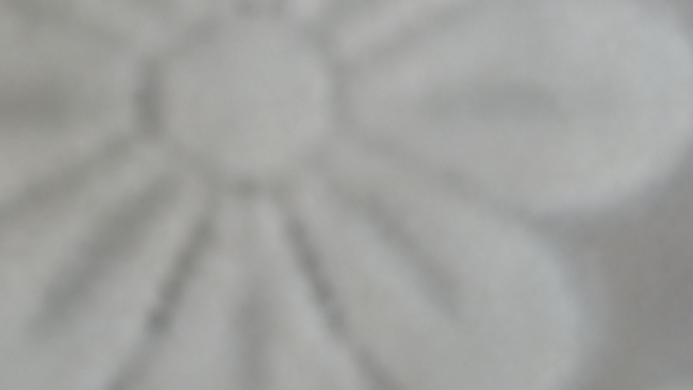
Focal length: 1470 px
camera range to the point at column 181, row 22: 14.8cm
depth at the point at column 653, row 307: 16.9cm
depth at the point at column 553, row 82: 16.0cm
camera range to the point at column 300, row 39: 15.1cm
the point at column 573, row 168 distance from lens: 16.2cm
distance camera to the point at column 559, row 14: 15.9cm
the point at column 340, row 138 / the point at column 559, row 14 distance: 2.7cm
